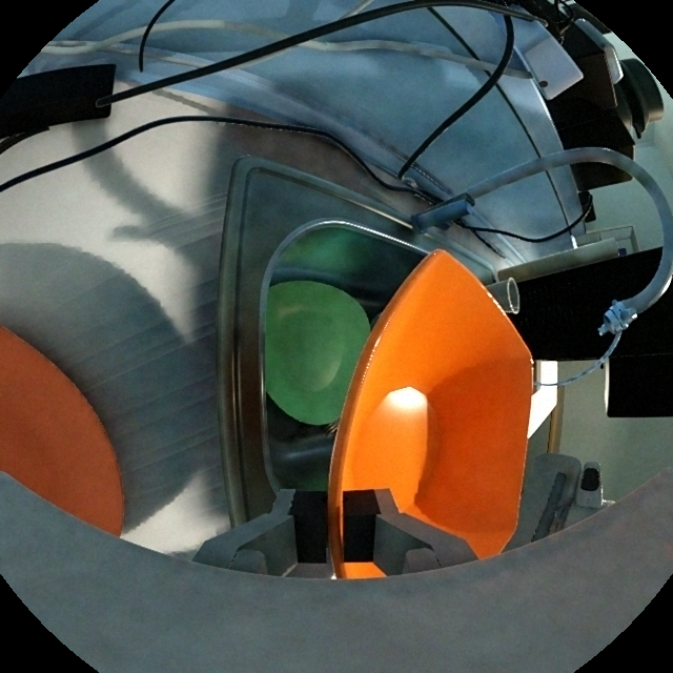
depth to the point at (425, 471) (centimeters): 17.8
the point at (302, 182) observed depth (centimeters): 26.6
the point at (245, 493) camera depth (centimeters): 21.0
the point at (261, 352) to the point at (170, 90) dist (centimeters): 28.7
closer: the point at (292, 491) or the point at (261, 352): point at (292, 491)
